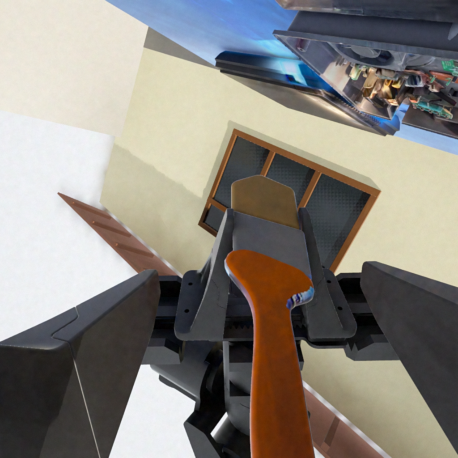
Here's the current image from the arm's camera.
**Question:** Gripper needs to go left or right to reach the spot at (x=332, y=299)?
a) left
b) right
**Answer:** b

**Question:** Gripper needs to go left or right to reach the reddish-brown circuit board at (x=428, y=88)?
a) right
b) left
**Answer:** a

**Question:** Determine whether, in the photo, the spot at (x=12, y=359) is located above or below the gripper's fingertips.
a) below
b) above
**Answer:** a

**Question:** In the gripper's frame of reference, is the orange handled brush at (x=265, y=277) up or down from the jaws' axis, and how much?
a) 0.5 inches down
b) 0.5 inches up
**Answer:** a

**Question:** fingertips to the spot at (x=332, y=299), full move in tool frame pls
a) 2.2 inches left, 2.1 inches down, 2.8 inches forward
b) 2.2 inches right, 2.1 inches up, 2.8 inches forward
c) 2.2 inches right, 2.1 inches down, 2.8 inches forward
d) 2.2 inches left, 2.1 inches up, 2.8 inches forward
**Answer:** c

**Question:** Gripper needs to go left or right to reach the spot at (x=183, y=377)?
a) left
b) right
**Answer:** a

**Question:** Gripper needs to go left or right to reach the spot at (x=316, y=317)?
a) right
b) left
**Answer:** a

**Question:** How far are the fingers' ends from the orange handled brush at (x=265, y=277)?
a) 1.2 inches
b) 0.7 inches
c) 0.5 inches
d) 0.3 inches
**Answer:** a

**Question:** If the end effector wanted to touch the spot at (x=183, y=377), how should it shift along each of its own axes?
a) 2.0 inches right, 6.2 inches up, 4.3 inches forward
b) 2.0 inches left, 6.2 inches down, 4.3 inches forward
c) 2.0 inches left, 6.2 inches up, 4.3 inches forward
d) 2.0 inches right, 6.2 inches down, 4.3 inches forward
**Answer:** b

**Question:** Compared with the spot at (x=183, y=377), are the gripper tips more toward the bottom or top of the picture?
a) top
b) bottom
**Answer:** a

